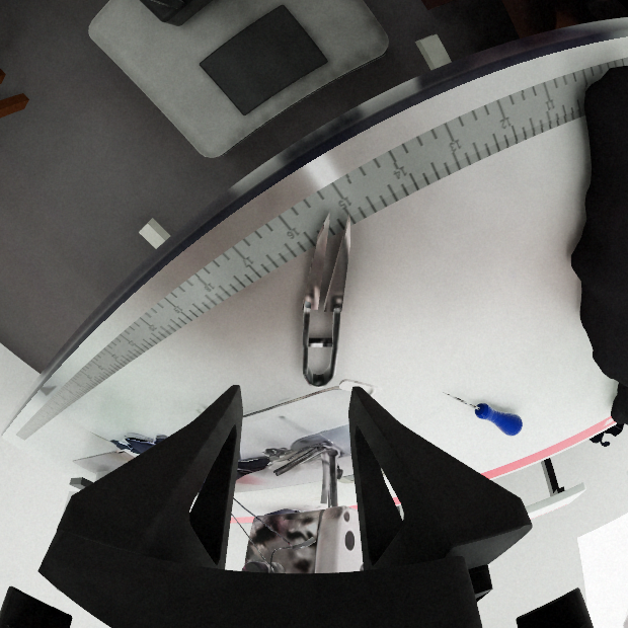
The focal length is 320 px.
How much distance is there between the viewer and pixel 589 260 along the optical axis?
112 millimetres

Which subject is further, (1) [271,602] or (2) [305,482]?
(2) [305,482]

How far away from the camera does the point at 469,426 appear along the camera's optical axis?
0.861 ft

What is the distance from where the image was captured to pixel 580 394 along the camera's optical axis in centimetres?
24.1

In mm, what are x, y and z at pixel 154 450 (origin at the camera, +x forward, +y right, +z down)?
(60, -36, 31)

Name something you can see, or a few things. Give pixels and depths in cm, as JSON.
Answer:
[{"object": "thread snips", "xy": [311, 292], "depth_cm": 14.7}, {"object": "blue handled awl", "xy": [512, 425], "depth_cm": 23.2}]

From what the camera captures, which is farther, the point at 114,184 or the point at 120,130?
the point at 114,184

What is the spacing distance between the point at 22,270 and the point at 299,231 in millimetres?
1522

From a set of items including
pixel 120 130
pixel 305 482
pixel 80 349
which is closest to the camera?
pixel 80 349

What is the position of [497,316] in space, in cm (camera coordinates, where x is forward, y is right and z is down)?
(16.5, 10.8, 0.1)

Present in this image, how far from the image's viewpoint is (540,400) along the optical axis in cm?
23.9

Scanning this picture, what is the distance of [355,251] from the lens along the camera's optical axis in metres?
0.137

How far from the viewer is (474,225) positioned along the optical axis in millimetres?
126

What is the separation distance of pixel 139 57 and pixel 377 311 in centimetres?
68.7

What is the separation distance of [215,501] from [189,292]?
10.2 centimetres

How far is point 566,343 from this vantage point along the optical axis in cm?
18.4

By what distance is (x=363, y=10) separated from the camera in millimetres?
393
